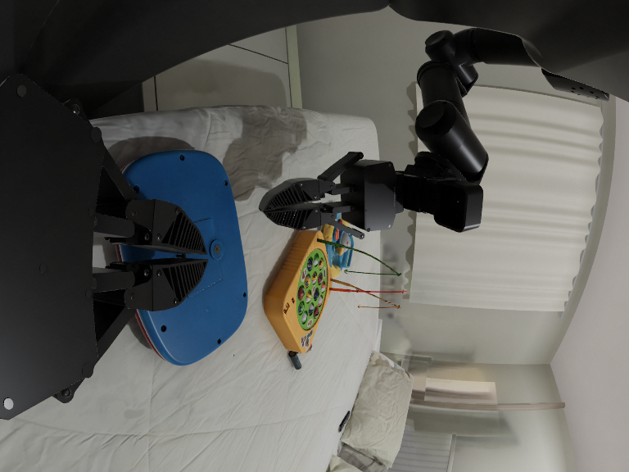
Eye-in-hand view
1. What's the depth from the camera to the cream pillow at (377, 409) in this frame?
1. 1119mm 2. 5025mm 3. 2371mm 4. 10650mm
1
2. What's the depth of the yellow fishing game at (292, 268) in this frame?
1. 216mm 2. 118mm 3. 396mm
3
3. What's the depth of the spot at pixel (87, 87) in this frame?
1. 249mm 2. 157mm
1
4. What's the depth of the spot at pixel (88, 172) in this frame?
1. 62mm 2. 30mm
1
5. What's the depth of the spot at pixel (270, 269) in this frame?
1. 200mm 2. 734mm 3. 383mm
3
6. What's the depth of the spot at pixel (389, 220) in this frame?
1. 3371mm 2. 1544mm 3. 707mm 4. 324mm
4
